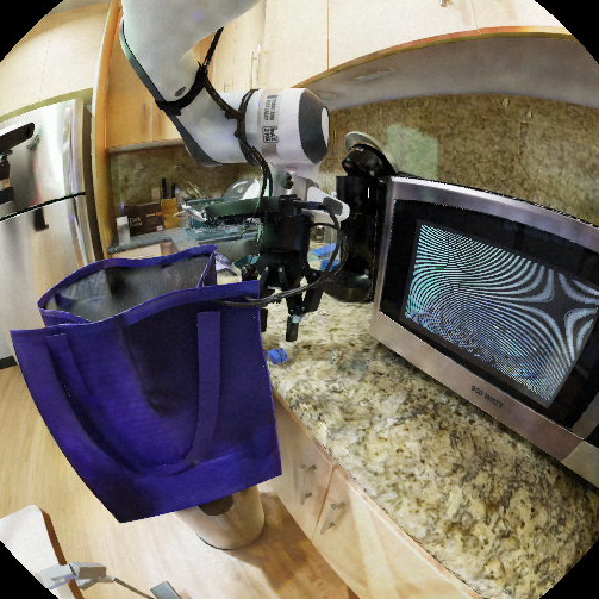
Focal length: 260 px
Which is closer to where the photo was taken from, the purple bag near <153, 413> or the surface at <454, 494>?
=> surface at <454, 494>
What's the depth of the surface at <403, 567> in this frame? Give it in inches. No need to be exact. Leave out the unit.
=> 9
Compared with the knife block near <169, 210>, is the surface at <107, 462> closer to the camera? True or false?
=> True.
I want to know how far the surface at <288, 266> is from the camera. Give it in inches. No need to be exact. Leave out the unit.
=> 14
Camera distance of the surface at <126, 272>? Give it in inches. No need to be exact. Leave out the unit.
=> 16
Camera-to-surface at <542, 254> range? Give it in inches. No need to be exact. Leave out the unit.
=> 7
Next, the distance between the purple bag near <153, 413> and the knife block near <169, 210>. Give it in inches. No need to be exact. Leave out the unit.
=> 60
